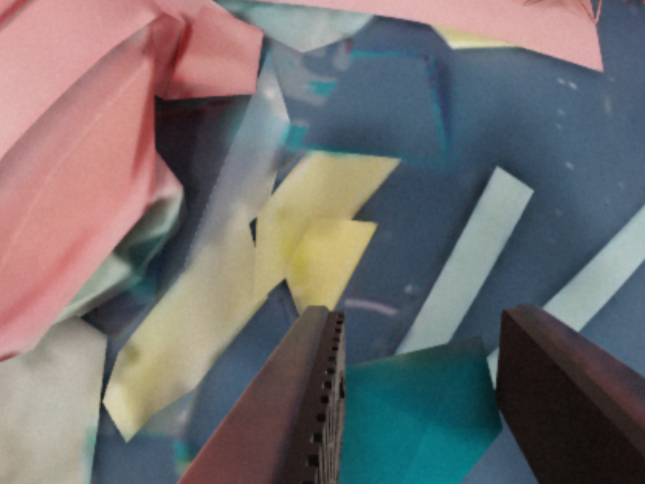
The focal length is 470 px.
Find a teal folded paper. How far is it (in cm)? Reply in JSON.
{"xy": [439, 408], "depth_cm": 8.9}
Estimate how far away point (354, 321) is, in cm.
17.3
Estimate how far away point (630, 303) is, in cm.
18.0
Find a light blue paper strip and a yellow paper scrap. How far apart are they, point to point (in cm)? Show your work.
Light blue paper strip: at (469, 256), depth ≈ 18.1 cm
Yellow paper scrap: at (310, 272), depth ≈ 17.5 cm
Offset in the image plane ≈ 6.1 cm
Depth offset = 18.1 - 17.5 = 0.6 cm
Total distance = √(offset in the image plane² + depth offset²) = √(6.1² + 0.6²) = 6.1 cm
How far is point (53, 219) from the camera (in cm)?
11.2
